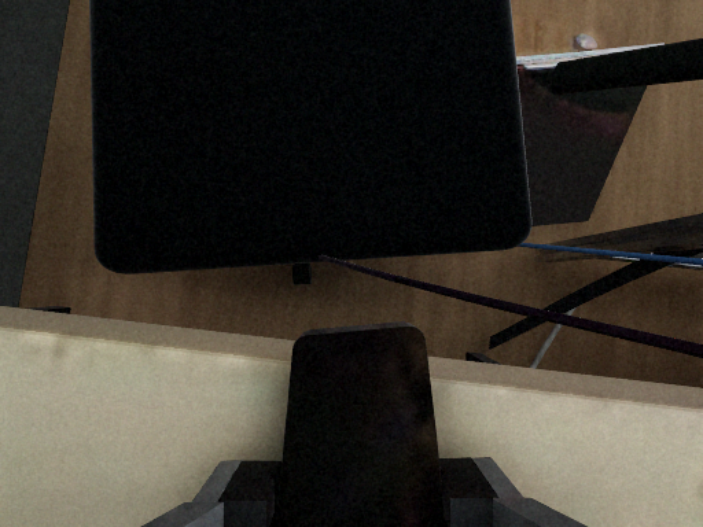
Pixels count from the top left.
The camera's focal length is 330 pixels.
Query: Which is farther from the spot the photo was taken from, the spot at x=324, y=194 or the spot at x=662, y=364?
Result: My answer is the spot at x=662, y=364.
Query: Does the camera see the spot at x=684, y=47 from a shorter distance than the spot at x=577, y=424?
Result: No
Query: Work out whether the spot at x=118, y=402 or the spot at x=228, y=91 is the more distant one.
Result: It would be the spot at x=228, y=91.
Query: What's the depth of the spot at x=413, y=504 in this frame?
Result: Looks like 7 cm.
Query: Distance between the spot at x=324, y=194 and the spot at x=577, y=424 please
Result: ~32 cm
Query: need distance the spot at x=118, y=402 to the spot at x=662, y=364
Result: Somewhere around 111 cm.
Query: how far is it the spot at x=228, y=91 to the spot at x=684, y=47
Result: Best guess: 45 cm.
